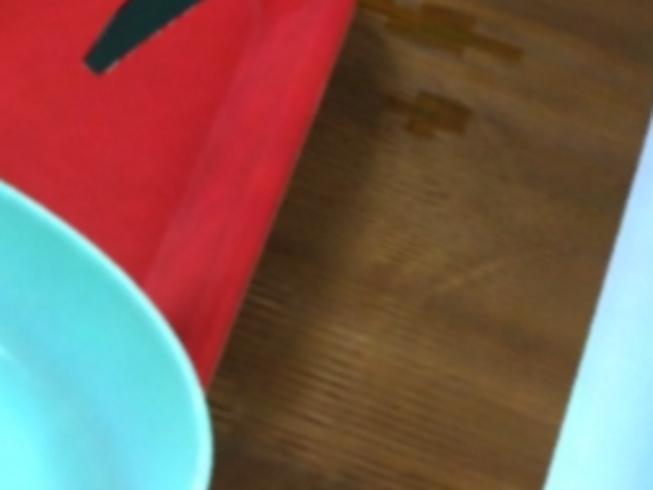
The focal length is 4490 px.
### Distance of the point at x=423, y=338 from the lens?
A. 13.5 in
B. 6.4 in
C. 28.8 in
C.

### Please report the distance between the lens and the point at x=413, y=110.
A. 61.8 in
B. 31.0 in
B.

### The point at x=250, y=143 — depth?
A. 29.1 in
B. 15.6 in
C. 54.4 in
A.

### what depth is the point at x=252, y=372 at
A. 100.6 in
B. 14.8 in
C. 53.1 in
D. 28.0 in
D.

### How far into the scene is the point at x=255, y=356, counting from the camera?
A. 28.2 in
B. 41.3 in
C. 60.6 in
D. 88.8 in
A.

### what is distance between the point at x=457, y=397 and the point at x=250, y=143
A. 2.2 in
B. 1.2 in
A.

